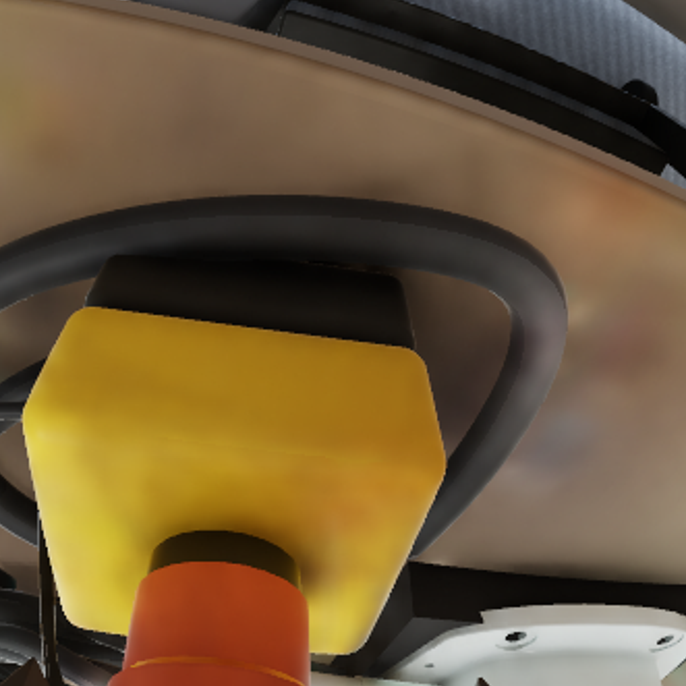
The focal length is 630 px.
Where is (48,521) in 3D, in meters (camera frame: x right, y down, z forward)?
(-0.055, 0.034, 0.107)

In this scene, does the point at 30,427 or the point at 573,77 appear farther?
the point at 573,77

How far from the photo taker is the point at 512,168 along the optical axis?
5.42 inches

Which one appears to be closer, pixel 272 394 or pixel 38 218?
pixel 272 394

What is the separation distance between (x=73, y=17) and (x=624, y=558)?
26.8cm

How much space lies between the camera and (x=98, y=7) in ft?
0.38

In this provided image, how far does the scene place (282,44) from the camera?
12.9 centimetres

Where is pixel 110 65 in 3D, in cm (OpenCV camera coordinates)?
(-5.0, -6.0, 12.1)

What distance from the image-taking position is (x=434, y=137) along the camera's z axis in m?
0.13

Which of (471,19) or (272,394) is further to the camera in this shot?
(471,19)

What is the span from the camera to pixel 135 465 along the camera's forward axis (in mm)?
98

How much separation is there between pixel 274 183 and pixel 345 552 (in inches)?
3.18

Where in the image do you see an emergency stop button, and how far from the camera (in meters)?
[199, 456], 0.098 meters

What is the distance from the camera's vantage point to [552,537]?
0.22 meters

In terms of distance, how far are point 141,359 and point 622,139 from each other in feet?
1.77

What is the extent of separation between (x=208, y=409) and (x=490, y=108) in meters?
0.10

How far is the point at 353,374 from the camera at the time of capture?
0.12 meters

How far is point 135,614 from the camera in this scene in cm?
9.9
